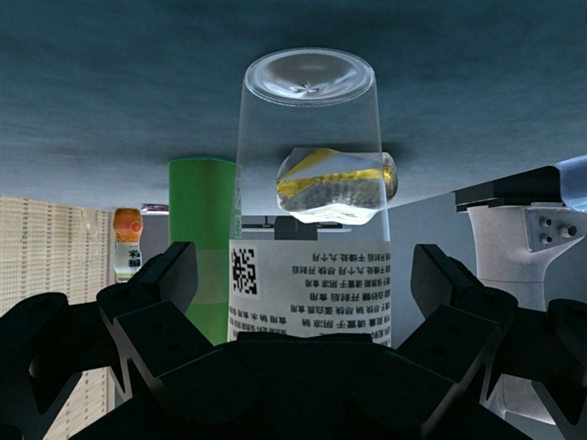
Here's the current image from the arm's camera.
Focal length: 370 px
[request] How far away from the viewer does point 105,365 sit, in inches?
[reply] Roughly 3.9 inches from the viewpoint.
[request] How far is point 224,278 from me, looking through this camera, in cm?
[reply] Somewhere near 31.6 centimeters.
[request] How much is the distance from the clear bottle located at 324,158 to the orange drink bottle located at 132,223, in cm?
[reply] ~85.1 centimeters
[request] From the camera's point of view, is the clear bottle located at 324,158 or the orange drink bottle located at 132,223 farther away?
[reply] the orange drink bottle
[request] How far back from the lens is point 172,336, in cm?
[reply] About 7.4 centimeters.
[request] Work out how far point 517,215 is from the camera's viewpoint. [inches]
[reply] 25.7 inches.
